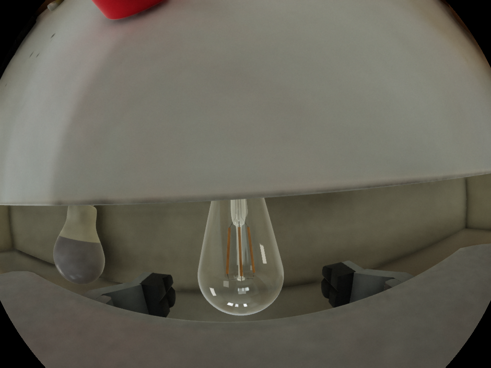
Measured along the approach axis, the fingertips are short of the light bulb at pixel column 71, row 252 by 0.026 m.
To aim the arm at the clear glass filament bulb at pixel column 231, row 229, jog it 0.009 m left and 0.024 m up.
With respect to the gripper tips, the lateral displacement of the light bulb at pixel column 71, row 252 is 0.155 m left.
With respect to the fingers, point column 423, row 230 is located on the right.
